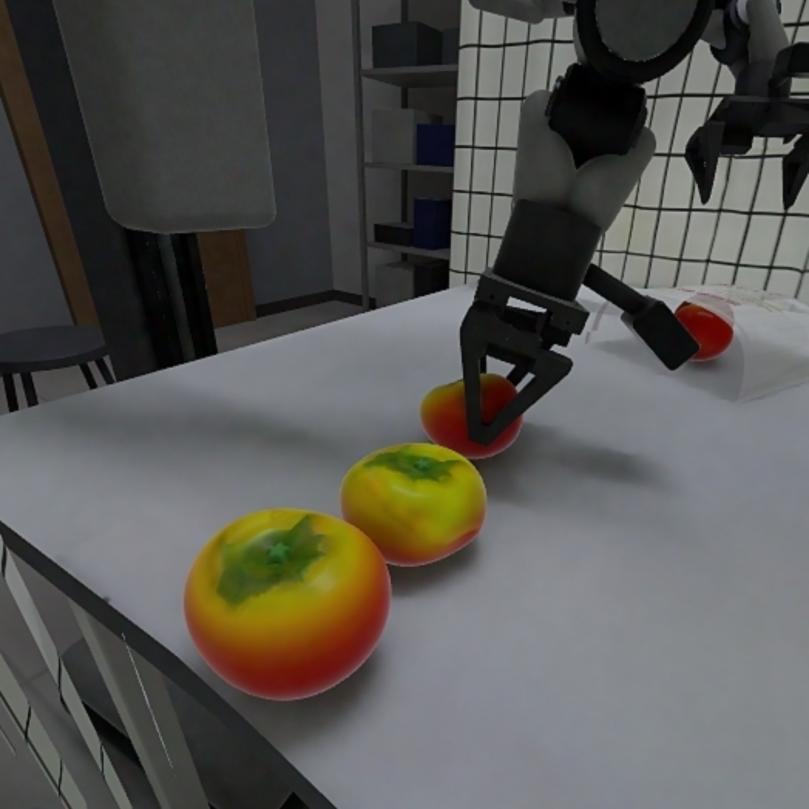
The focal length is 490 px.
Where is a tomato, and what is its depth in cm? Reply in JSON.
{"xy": [397, 499], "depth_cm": 22.3}
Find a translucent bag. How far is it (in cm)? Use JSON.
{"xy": [778, 340], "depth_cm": 48.6}
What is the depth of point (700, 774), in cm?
17.1
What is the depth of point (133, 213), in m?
0.49
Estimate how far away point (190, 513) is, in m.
0.28
